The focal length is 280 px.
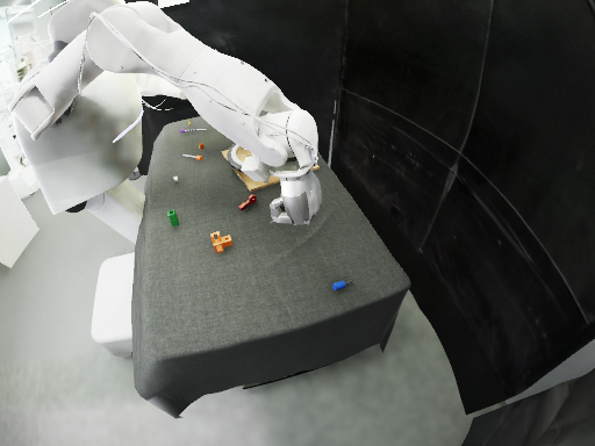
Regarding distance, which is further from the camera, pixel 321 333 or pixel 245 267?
pixel 245 267

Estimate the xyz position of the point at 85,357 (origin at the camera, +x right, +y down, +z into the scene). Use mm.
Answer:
(-1135, 718, 1102)

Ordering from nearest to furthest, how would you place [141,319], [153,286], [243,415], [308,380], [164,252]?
[141,319] → [153,286] → [164,252] → [243,415] → [308,380]

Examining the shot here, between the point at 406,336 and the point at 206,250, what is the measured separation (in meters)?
1.07

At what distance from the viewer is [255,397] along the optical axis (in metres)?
1.06

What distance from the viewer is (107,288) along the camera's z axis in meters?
1.17

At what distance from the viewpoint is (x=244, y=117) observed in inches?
15.16

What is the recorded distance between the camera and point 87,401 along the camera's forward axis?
0.93 m

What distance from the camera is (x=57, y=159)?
530 millimetres

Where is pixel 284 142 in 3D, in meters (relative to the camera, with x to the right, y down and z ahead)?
(-0.021, -0.124, 0.425)

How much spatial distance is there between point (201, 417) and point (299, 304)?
0.88 m

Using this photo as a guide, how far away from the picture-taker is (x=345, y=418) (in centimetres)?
98.4

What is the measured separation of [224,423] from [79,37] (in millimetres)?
1327

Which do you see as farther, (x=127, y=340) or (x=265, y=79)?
(x=127, y=340)

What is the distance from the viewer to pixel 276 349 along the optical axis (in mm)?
577

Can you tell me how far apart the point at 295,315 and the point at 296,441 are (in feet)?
2.57

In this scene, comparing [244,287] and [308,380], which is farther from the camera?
[308,380]

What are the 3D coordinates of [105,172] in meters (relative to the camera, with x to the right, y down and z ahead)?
(-0.508, -0.134, 0.624)

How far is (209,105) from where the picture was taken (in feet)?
1.23

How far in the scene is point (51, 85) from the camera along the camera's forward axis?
0.33m

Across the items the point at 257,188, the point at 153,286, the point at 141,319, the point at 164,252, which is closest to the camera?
the point at 141,319

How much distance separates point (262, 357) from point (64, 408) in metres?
1.31

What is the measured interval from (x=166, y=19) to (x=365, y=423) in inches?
55.74
